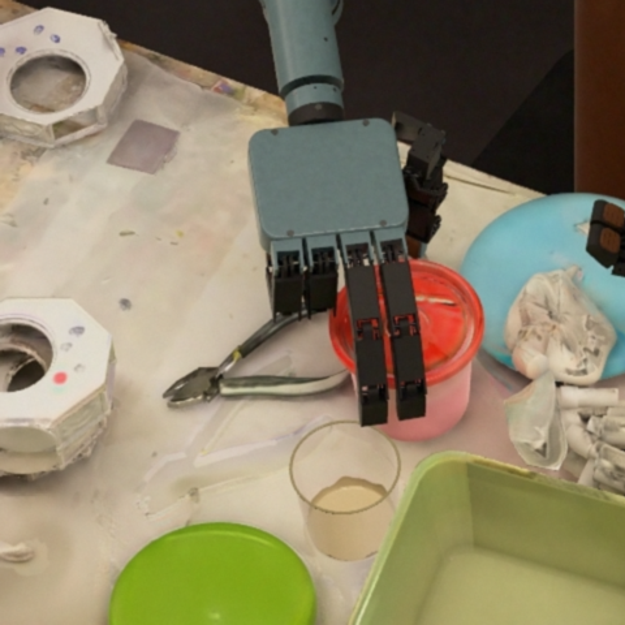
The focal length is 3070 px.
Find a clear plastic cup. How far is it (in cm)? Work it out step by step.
Pixel: (350, 522)
Edge pixels: (345, 420), (345, 562)
Size in pixels = 562 − 420 = 142 px
Physical size ≈ 10.6 cm
Distance from the camera = focal length × physical size ÷ size in pixels = 3070 × 10.6 ÷ 142 = 229.2 cm
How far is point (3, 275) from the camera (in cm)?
244.3
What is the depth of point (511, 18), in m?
3.562
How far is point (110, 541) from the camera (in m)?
2.298
